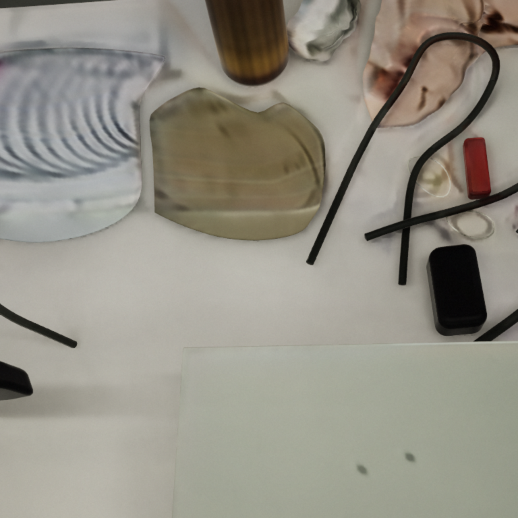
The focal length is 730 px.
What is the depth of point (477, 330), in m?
0.603
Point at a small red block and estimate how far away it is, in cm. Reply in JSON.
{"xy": [480, 170], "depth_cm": 66.7}
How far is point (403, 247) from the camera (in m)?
0.649
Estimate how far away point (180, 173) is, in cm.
70.3
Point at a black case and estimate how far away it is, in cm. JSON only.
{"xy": [448, 306], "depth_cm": 60.0}
